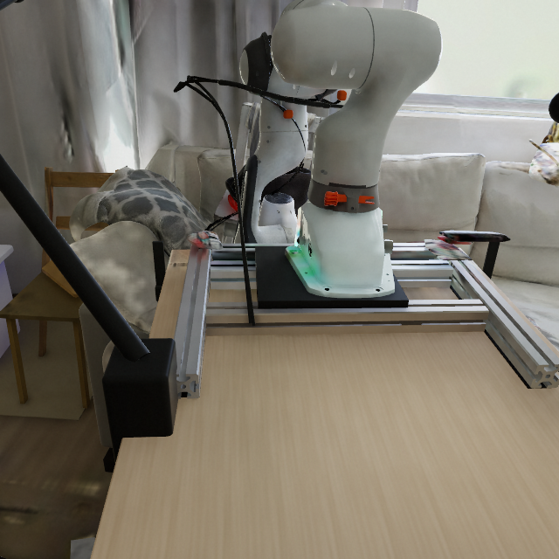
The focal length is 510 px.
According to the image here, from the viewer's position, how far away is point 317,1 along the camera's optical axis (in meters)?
0.830

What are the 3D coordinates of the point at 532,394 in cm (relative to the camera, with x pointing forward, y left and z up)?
(66.7, -32.8, -14.9)

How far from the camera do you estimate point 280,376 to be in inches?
26.94

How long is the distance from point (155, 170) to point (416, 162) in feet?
3.009

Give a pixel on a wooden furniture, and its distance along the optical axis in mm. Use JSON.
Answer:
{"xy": [48, 300], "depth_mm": 1722}

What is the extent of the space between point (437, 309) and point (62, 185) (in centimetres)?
152.0

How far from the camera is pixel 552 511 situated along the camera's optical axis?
20.03 inches

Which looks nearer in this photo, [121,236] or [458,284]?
[458,284]

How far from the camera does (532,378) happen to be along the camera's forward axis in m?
0.669

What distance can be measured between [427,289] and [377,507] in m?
0.488

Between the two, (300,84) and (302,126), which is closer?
(300,84)

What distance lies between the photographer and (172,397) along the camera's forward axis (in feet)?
1.918

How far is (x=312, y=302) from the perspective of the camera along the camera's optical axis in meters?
0.760

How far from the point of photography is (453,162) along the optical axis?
1.665 metres

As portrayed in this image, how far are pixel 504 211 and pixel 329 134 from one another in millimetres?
1148

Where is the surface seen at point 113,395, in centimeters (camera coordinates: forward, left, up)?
(55.0, 17.8, -12.4)

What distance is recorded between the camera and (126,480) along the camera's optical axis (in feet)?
1.727

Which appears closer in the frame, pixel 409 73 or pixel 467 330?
pixel 409 73
